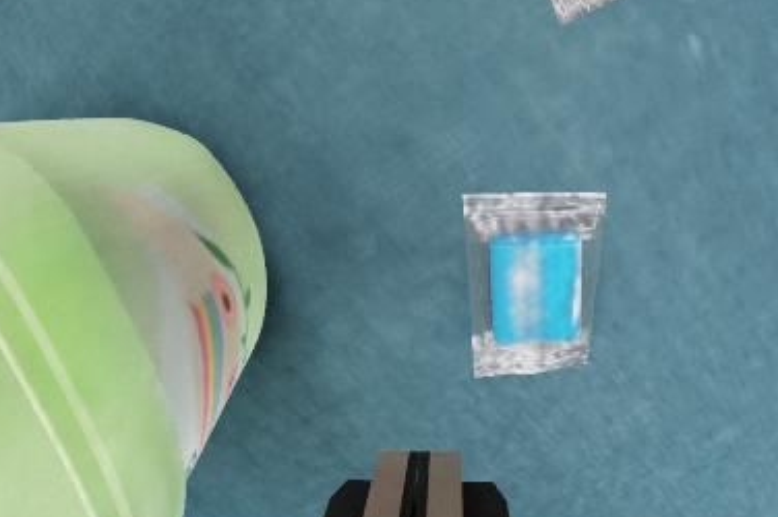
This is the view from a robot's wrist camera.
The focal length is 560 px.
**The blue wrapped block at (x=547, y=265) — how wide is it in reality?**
Close to 4 cm.

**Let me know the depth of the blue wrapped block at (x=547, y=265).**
The blue wrapped block at (x=547, y=265) sits about 18 cm away.

